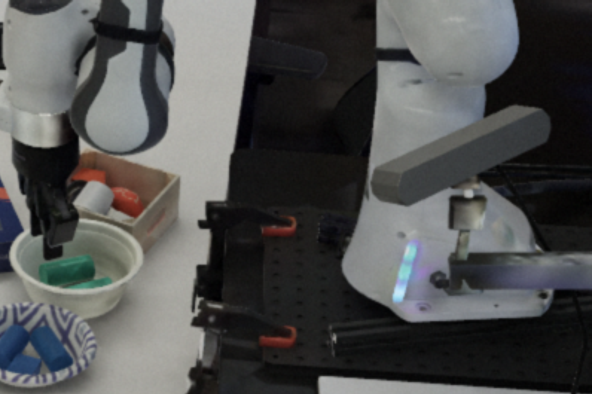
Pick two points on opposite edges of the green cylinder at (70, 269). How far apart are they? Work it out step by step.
Physical span ≈ 6.4 cm
Opposite edges: (40, 276), (93, 265)
Span in pixels = sqrt((93 - 40)^2 + (276 - 265)^2) = 54 px
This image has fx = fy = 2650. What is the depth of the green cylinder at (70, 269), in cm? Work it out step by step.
Depth = focal length * physical span / span in pixels = 2650 * 6.4 / 54 = 314.1 cm
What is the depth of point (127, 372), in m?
2.978
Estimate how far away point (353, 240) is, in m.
2.804
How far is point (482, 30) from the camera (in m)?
2.520
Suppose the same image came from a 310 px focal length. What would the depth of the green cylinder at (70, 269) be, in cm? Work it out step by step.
Depth = focal length * physical span / span in pixels = 310 * 6.4 / 54 = 36.7 cm
